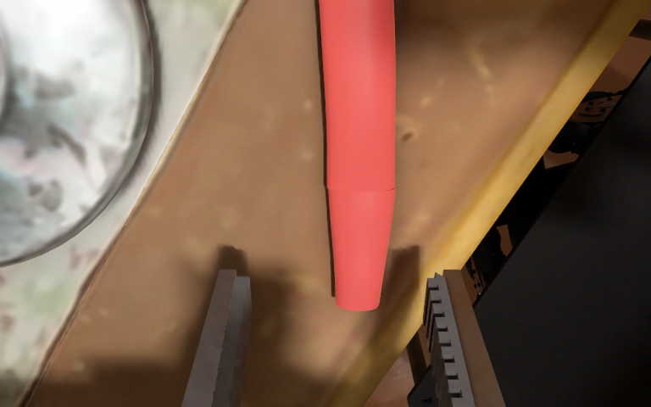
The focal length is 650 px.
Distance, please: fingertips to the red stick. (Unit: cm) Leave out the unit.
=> 3.9
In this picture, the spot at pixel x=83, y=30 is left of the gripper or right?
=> left
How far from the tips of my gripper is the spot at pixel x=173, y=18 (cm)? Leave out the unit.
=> 7.3
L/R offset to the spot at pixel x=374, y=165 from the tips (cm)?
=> right by 0.8
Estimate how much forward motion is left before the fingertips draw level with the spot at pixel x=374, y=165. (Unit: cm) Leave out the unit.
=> 2.4
